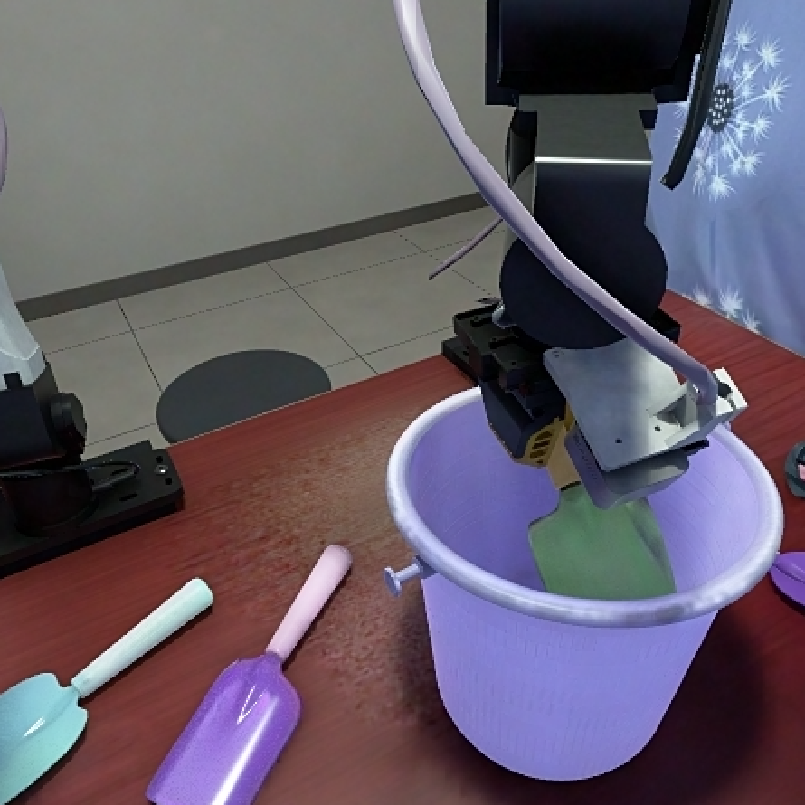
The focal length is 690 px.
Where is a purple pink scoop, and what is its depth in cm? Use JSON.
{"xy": [221, 782], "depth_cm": 41.3}
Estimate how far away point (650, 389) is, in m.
0.32
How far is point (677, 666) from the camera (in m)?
0.37
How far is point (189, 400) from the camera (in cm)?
125.7
